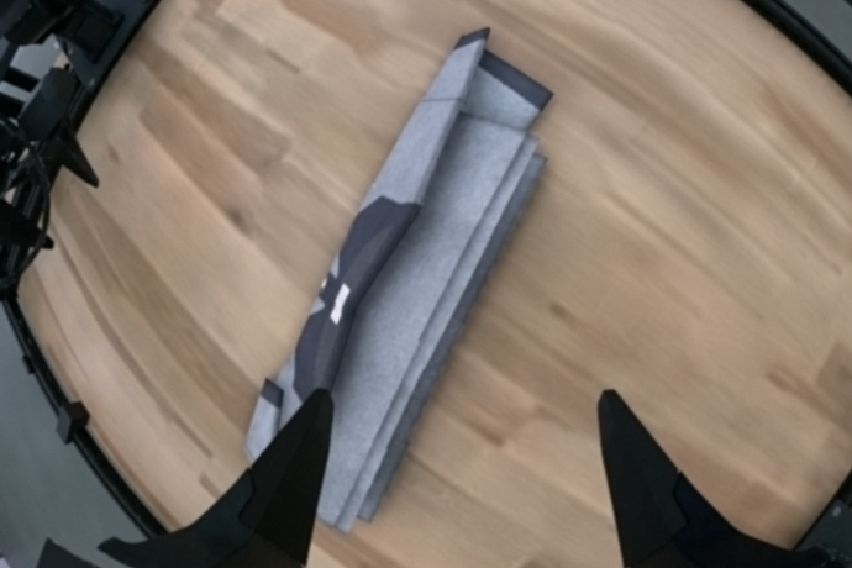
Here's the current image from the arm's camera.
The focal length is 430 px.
Relative to my fingertips, how far to the side is the folded garment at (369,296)?
Answer: Left by 2.5 inches
Relative to my fingertips, how far to the side is the surface at (480,5)?
Answer: Right by 0.3 inches
Relative to my fingertips, how far to the side is the surface at (732,75)?
Answer: Right by 8.2 inches
Relative to my fingertips, how far to the side is the surface at (414,230)?
Answer: Left by 1.3 inches
Tool tip moves 3 inches along its heading. Still short of the folded garment afterwards?
Answer: Yep
Report the distance the surface at (732,75) lies ahead of the fingertips along the gripper's heading.
Answer: 9.2 inches
